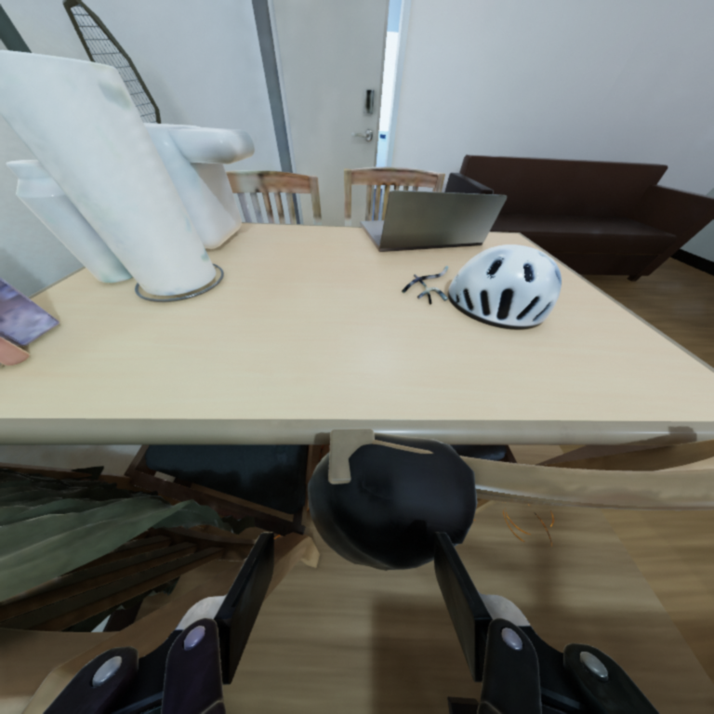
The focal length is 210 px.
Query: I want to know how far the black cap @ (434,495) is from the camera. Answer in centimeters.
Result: 12.7 cm
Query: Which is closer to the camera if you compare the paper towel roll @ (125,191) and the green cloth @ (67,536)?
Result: The green cloth
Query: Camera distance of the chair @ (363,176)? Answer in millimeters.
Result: 975 mm
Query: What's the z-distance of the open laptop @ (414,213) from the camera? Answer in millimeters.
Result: 548 mm
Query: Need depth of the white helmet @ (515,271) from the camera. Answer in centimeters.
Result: 35.5 cm
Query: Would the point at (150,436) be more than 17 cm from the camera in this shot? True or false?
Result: True
